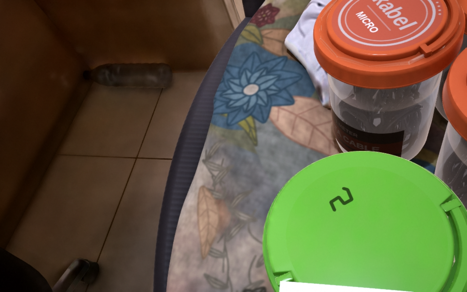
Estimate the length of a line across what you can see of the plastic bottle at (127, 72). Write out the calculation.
Physical span ≈ 7.6 cm
Edges: (127, 63), (127, 87)
Span in pixels = 87 − 63 = 24 px
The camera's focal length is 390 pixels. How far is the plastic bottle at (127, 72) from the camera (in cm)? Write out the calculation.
Depth = focal length × physical span / span in pixels = 390 × 7.6 / 24 = 123.5 cm
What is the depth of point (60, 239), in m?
1.054
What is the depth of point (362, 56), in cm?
27.8
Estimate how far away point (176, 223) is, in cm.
42.7
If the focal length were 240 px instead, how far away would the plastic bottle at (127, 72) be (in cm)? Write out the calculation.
Depth = focal length × physical span / span in pixels = 240 × 7.6 / 24 = 76.0 cm
